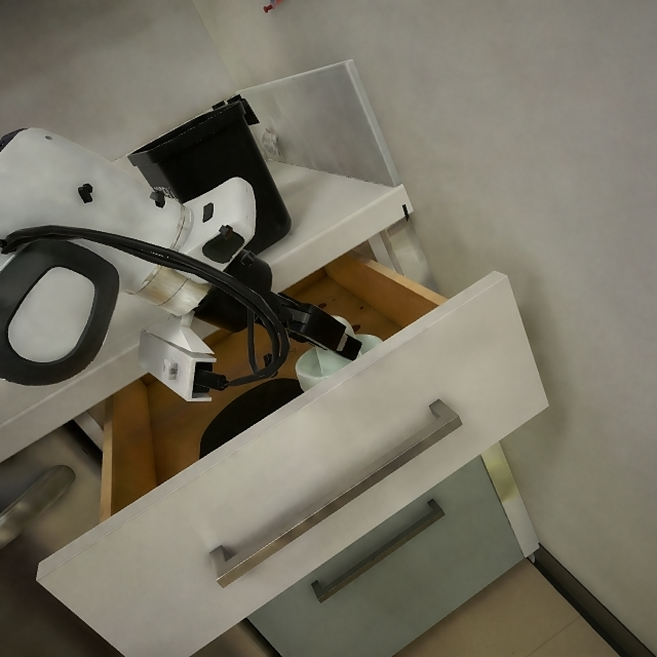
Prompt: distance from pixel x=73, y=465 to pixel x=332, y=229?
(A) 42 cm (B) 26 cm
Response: (A)

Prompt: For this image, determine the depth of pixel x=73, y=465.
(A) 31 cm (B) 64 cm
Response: (B)

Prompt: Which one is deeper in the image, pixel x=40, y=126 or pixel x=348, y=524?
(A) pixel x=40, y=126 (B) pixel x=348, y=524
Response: (A)

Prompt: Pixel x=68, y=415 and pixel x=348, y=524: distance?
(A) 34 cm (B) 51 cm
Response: (A)

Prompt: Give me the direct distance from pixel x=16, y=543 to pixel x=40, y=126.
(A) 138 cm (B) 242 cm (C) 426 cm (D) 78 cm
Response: (D)

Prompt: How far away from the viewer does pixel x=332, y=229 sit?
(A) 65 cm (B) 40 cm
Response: (A)

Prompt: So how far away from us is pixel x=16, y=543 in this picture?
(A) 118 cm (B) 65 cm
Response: (B)

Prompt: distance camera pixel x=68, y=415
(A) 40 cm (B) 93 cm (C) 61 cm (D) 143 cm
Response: (C)

